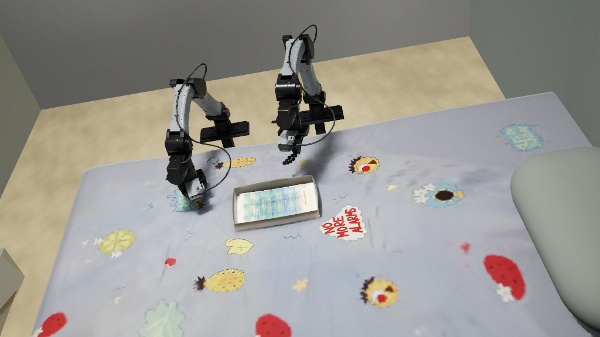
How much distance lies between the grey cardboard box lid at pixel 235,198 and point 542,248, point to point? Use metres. 1.04
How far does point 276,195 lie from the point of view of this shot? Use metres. 2.16
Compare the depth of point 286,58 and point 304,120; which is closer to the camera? point 286,58
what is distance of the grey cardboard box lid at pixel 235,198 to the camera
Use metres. 2.17
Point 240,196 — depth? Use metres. 2.17
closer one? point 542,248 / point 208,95 point 542,248
